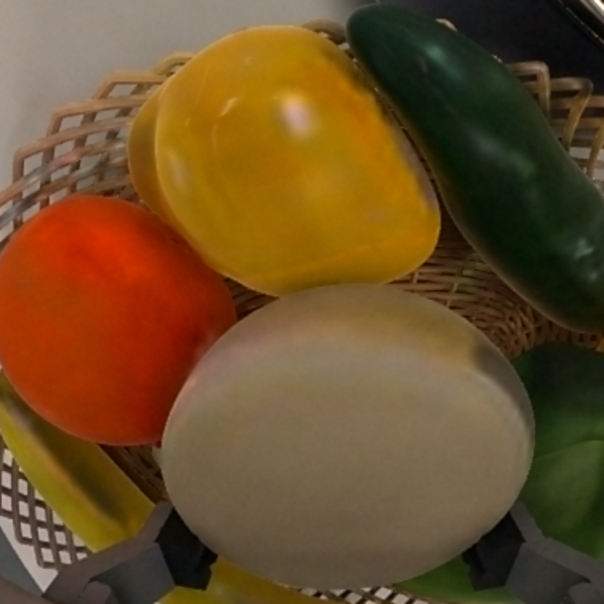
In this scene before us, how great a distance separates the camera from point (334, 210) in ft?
0.221

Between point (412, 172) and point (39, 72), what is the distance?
0.180 meters

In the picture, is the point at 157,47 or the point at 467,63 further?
the point at 157,47

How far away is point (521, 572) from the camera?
0.064 metres

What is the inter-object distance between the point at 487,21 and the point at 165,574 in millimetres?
171

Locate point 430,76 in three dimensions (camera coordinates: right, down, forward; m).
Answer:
(0.021, -0.038, 0.054)

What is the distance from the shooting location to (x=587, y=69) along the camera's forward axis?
0.070 m

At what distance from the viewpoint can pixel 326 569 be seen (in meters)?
0.078

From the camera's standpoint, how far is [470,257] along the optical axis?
145 millimetres

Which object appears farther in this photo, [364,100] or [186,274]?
[186,274]

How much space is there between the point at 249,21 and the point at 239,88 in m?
0.119

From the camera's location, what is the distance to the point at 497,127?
0.060m

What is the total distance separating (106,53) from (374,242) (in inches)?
5.95

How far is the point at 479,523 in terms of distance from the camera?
6.9 cm

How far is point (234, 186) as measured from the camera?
0.059m

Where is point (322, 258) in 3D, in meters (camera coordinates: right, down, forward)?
(0.004, -0.009, 0.076)

